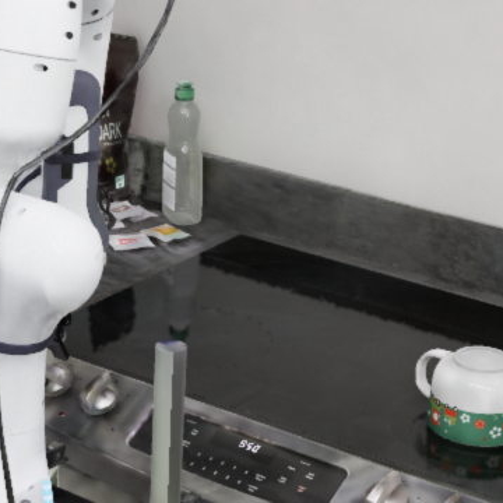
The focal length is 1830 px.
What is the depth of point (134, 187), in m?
3.024
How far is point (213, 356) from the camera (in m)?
2.426
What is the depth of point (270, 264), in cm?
273.7
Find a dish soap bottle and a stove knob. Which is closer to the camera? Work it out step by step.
Dish soap bottle: at (185, 176), depth ≈ 286.7 cm
Stove knob: at (104, 397), depth ≈ 231.6 cm
Depths: 231.6 < 286.7
Answer: stove knob
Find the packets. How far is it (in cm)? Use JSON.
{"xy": [115, 242], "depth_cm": 281.8}
